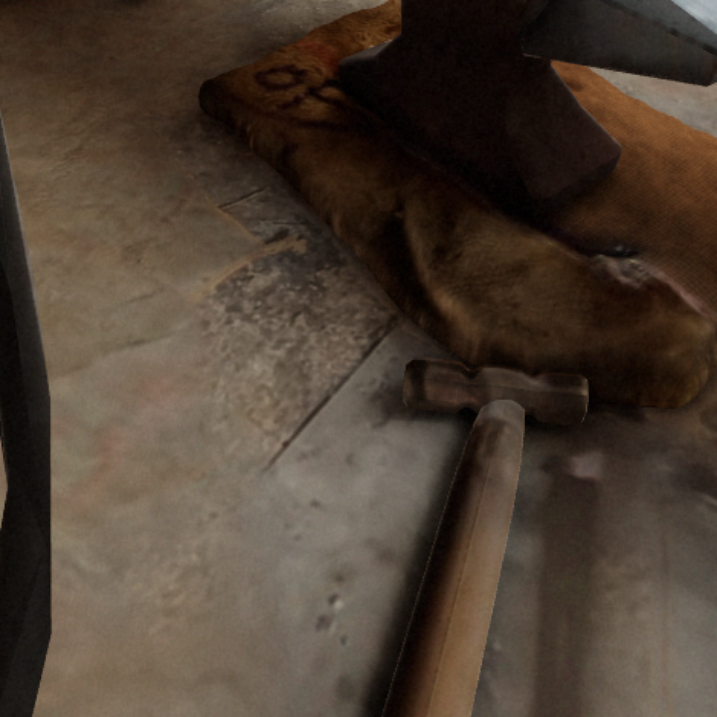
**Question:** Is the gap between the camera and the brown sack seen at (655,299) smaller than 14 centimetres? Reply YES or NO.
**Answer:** NO

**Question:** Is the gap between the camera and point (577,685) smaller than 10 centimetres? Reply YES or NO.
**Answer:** NO

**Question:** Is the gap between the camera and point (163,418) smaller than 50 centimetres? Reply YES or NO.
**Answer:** YES

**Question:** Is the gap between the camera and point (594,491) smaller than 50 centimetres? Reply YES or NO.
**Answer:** YES

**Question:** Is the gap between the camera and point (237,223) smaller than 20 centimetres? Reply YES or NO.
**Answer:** NO

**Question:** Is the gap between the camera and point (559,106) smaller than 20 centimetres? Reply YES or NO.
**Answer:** NO

